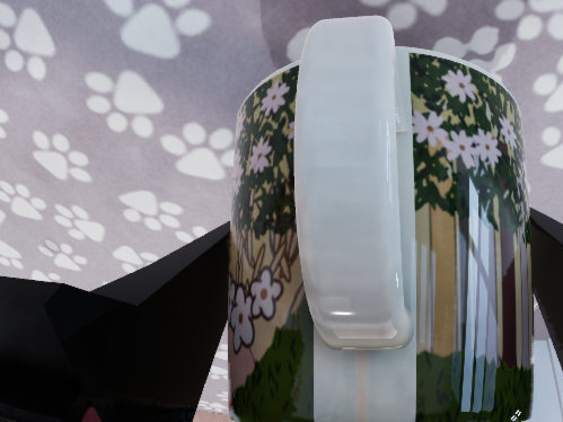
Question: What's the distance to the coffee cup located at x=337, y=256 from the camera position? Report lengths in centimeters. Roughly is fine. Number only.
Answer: 6

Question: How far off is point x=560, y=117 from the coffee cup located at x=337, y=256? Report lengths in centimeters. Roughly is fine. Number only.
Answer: 15

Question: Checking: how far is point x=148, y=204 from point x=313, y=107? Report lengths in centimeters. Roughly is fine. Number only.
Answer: 17

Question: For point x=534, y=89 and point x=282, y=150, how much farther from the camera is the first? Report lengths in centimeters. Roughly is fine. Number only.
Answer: 5

